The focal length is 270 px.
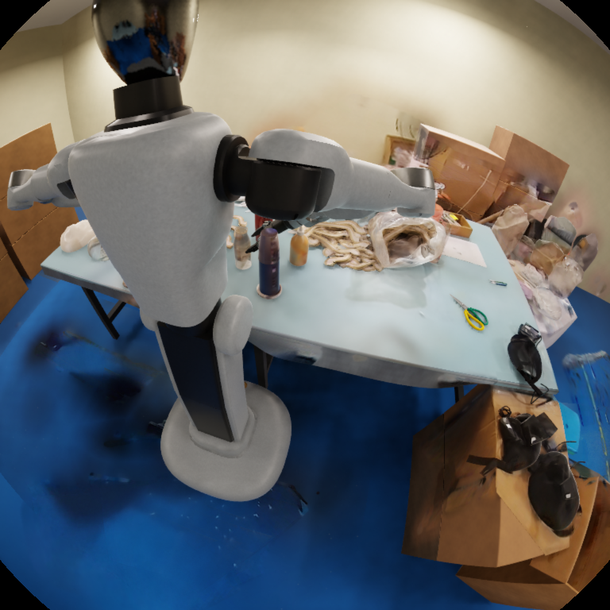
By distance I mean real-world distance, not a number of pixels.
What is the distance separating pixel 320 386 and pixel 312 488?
0.58m

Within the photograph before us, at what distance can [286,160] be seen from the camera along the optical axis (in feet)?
0.97

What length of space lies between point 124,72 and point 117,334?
176.2 cm

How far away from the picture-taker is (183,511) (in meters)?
0.95

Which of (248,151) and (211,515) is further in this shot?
(211,515)

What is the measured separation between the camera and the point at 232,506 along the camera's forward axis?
1.01 meters

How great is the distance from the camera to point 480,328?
89.0cm

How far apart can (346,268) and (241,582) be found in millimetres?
1483

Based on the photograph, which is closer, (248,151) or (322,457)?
(248,151)

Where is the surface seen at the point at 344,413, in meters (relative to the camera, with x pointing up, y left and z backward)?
(-0.589, -0.214, -1.401)

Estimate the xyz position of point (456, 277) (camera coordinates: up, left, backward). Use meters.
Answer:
(0.124, -0.683, -1.104)

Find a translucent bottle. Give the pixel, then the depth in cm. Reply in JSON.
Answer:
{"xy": [241, 245], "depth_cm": 92.7}

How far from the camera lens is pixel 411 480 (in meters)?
1.13

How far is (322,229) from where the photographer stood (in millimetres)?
1188

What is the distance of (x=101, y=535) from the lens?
2.416ft

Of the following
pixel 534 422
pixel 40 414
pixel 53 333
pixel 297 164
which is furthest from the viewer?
pixel 53 333

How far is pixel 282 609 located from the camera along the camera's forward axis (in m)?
0.66

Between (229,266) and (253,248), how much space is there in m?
0.17

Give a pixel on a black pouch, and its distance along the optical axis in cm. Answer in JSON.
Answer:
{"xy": [518, 353], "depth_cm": 82.7}
